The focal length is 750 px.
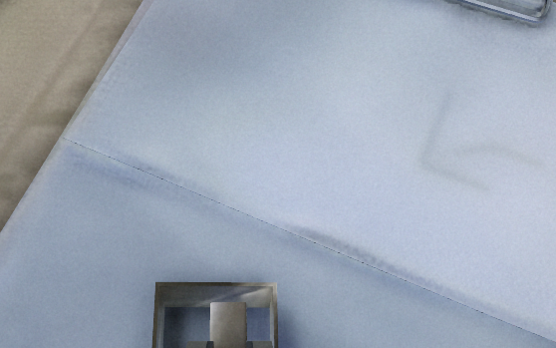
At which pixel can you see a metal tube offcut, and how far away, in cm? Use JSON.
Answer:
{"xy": [163, 299], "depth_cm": 26.2}

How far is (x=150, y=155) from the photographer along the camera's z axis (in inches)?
11.69

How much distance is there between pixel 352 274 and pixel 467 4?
0.139 meters

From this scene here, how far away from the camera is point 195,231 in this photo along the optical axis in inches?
11.22

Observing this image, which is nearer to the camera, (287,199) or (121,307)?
(121,307)

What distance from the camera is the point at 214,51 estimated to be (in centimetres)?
32.1

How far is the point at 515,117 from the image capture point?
1.024ft

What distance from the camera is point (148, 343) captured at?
0.265 m

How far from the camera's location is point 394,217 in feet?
0.950

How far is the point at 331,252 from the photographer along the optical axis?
0.932 feet

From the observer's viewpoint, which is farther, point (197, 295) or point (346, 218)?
point (346, 218)

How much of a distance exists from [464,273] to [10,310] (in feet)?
0.543

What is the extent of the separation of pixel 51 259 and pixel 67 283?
12 mm

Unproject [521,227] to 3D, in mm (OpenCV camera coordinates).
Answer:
(92, 20, 290)

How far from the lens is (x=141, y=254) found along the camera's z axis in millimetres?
280

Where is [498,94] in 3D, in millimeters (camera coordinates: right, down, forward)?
(91, -33, 317)

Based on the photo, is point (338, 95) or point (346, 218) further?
point (338, 95)

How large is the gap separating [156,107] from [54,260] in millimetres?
75
